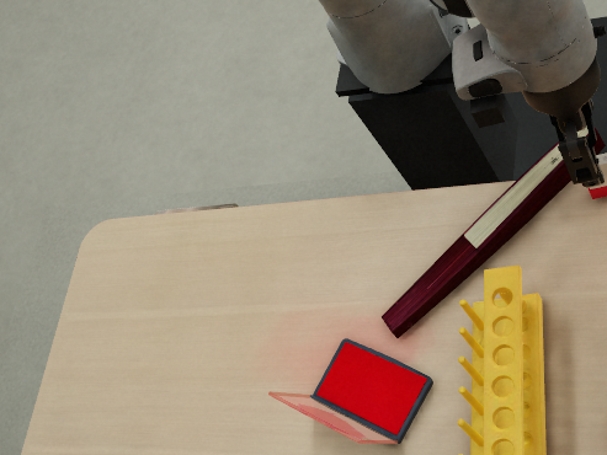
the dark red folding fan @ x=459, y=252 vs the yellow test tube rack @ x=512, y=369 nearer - The yellow test tube rack
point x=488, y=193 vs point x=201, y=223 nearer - Point x=488, y=193
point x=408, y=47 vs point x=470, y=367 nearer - Point x=470, y=367
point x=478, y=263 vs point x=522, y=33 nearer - Point x=522, y=33
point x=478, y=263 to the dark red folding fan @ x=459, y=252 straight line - 2.4 cm
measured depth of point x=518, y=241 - 115.1 cm
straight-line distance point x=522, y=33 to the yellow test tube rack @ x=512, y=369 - 33.2 cm
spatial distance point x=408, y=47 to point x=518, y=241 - 29.5 cm
